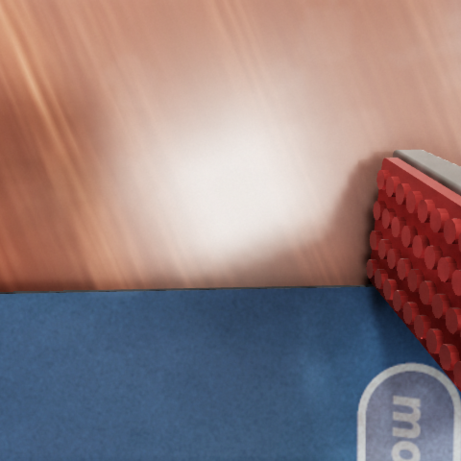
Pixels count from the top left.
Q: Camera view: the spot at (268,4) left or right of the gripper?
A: right
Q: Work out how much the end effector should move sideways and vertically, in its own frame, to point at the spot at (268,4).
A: right 22 millimeters; up 34 millimeters
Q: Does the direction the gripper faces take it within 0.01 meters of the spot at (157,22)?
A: nope
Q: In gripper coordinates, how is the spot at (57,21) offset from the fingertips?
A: left 14 millimeters; up 31 millimeters; forward 6 millimeters
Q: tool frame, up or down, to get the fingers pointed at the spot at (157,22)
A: up
